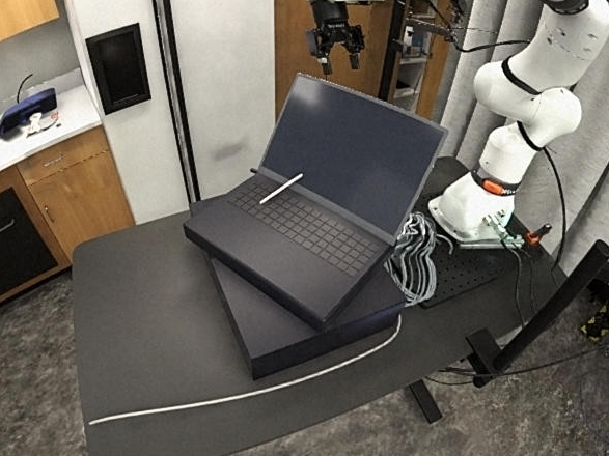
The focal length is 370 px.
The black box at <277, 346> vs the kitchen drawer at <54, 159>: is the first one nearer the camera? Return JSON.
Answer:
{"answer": true}
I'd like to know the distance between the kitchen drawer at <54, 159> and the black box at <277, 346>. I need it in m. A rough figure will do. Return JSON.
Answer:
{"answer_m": 1.53}
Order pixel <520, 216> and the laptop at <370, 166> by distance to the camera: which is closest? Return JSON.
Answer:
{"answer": "laptop at <370, 166>"}
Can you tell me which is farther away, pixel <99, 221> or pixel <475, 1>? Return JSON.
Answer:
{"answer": "pixel <99, 221>"}
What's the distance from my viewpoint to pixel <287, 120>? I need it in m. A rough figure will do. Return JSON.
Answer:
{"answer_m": 0.77}
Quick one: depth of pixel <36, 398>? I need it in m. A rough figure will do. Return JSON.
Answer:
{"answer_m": 1.37}
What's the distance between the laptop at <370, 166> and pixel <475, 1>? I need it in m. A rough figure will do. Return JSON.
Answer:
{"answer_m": 0.86}
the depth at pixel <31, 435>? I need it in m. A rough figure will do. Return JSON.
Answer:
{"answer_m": 1.22}
